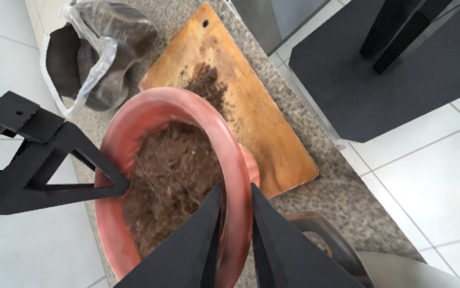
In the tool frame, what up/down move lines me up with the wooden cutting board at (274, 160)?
0.047 m down
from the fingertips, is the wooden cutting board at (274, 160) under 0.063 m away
Nope
